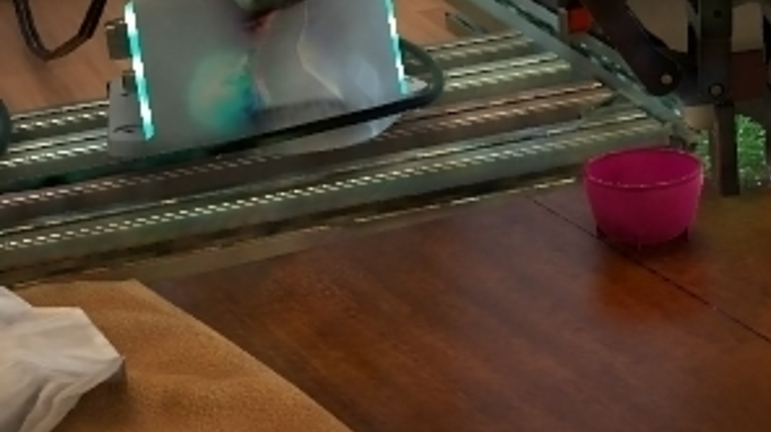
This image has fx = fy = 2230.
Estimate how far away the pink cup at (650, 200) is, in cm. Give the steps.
True size ≈ 5.3 cm
Opposite edges: (588, 200), (697, 200)
Size in the image = 697 - 588 = 109 px
Distance = focal length * true size / size in the image = 2230 * 5.3 / 109 = 108.4 cm
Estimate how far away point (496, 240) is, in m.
1.105
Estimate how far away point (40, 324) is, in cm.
96.8
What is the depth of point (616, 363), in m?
0.960
